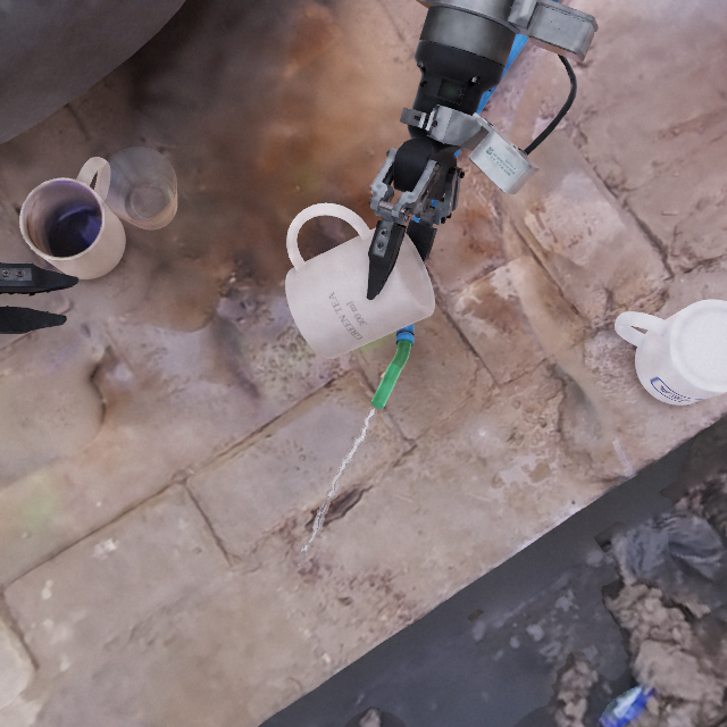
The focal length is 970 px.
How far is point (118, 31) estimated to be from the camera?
903 mm

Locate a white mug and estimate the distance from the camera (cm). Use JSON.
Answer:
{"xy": [310, 295], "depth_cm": 76.8}

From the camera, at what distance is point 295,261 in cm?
78.1

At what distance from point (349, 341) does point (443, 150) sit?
0.546 feet

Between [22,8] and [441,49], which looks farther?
[22,8]

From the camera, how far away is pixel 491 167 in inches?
28.60

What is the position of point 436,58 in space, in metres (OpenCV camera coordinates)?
(0.054, -0.225, 0.717)

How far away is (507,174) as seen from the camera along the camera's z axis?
72.2cm

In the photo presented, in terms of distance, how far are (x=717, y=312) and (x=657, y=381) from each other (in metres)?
0.086

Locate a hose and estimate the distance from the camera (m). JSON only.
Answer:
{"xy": [383, 390], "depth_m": 0.926}

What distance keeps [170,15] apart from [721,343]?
0.615 metres

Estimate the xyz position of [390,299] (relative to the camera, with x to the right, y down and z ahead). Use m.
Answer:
(0.021, -0.049, 0.749)

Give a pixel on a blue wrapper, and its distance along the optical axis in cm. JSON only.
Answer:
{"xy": [611, 717], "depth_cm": 129.2}

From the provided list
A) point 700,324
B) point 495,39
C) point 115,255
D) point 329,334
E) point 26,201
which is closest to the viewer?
point 495,39

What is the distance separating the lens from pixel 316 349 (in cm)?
78.5

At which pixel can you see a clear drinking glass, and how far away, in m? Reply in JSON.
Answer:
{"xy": [144, 202], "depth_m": 1.023}

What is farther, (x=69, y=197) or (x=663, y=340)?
(x=69, y=197)

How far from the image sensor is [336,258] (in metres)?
0.768

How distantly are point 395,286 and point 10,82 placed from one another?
399 millimetres

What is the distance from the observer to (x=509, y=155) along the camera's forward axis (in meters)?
0.721

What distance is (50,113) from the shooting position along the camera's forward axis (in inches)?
37.55
